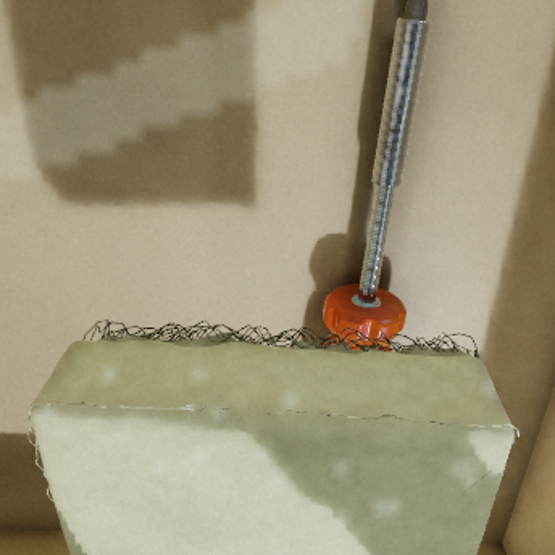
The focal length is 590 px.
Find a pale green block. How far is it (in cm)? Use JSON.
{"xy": [307, 488], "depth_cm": 8.5}
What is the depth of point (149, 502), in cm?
8.9
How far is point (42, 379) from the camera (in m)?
0.256
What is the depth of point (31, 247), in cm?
22.4
